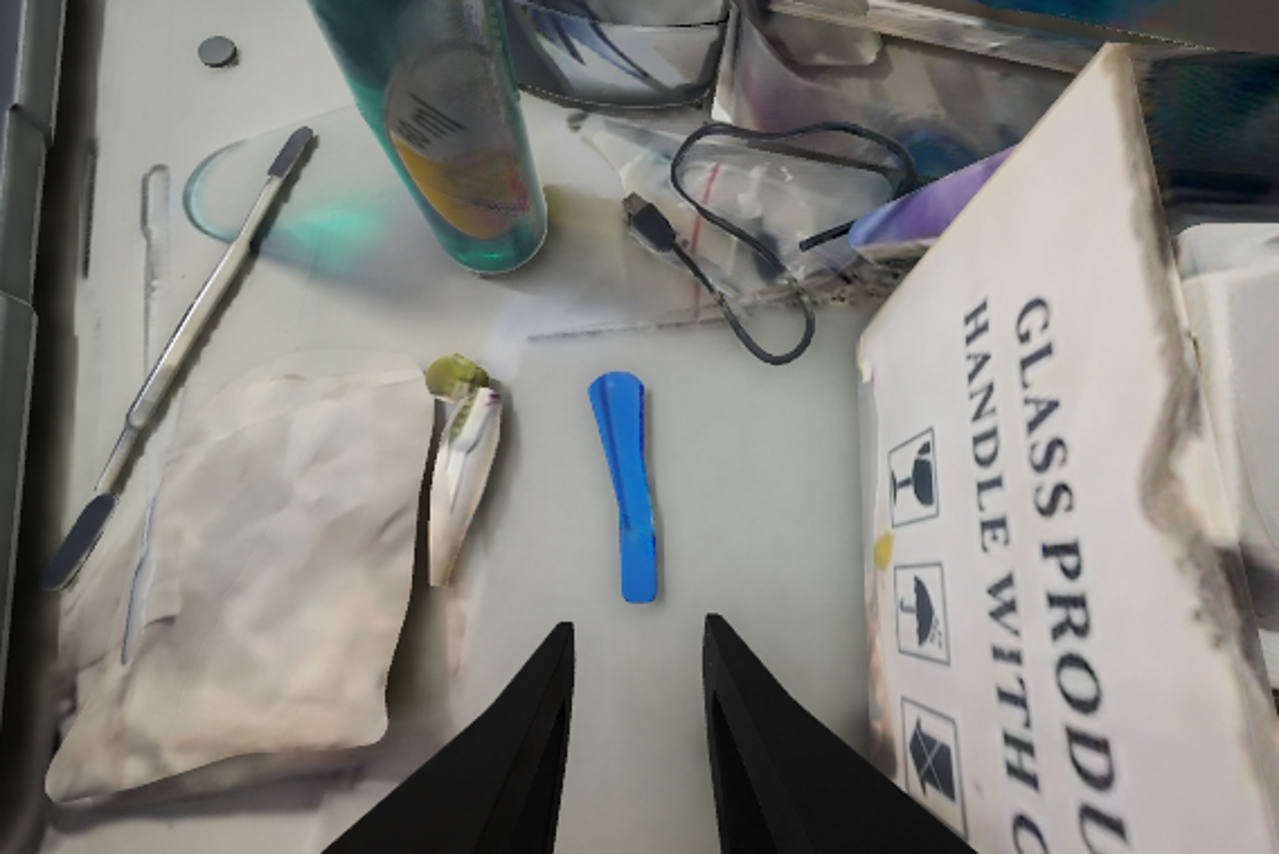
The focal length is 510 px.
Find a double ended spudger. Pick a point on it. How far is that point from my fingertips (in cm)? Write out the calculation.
Where the fingertips would meet: pixel (639, 642), depth ≈ 11.0 cm
Double ended spudger: pixel (165, 366), depth ≈ 16.1 cm
Forward = object depth − fingertip depth = 16.1 − 11.0 = 5.1 cm
Right of the fingertips ≈ -15.1 cm
Down from the fingertips ≈ -6.8 cm
Distance = √(forward² + right² + down²) = √(5.1² + (-15.1)² + (-6.8)²) = 17.3 cm
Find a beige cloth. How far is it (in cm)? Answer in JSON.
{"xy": [293, 607], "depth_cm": 13.6}
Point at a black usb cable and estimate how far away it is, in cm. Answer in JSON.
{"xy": [649, 228], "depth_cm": 17.5}
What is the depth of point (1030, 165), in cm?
9.3
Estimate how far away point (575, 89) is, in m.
0.187
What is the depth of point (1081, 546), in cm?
7.5
